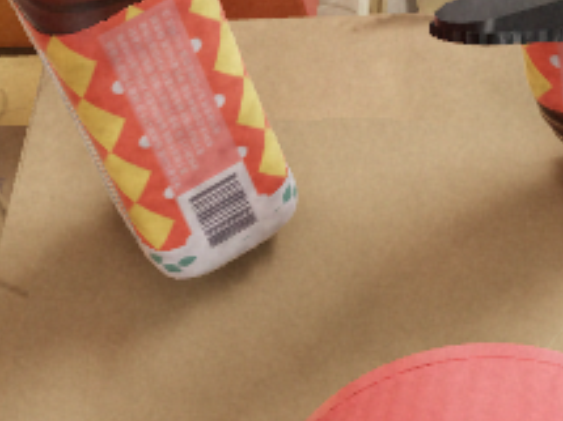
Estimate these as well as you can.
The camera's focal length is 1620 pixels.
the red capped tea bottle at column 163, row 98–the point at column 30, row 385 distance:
13.3 centimeters.
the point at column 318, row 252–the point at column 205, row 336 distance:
4.9 centimeters.
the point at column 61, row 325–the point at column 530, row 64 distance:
19.8 centimeters.
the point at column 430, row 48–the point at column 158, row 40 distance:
16.5 centimeters.
